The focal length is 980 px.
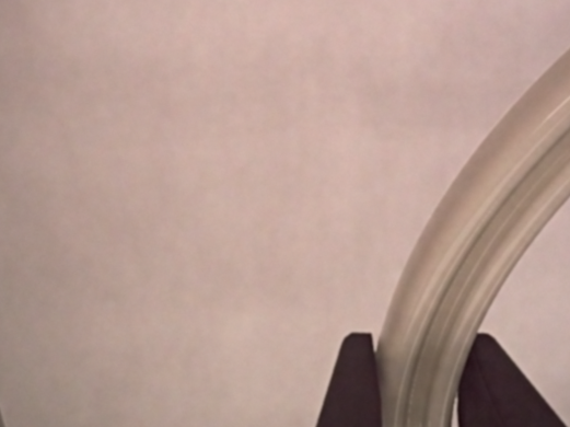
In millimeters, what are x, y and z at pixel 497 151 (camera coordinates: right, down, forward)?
(21, -6, 94)

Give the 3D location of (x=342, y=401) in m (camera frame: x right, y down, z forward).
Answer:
(0.006, 0.020, 0.103)

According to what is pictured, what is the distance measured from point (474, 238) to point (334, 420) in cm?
2.3

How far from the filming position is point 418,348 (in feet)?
0.356

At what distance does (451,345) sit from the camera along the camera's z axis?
0.108 meters

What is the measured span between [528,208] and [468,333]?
17 millimetres

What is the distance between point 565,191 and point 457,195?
1.0cm

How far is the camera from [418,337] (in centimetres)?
10.7

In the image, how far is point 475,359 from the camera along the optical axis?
4.47 inches

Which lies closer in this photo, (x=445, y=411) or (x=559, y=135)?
(x=559, y=135)

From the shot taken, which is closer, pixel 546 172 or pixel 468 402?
pixel 546 172

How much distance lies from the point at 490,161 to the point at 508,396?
0.026 m

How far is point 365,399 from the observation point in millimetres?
103

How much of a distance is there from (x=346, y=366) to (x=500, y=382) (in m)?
0.017

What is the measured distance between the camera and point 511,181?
94 millimetres

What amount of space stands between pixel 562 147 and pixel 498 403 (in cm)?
2.8

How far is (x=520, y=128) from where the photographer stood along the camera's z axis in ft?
0.302

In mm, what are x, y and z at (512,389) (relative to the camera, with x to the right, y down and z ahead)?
(25, 19, 105)

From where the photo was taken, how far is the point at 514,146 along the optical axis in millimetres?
92

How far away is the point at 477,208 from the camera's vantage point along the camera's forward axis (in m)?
0.096
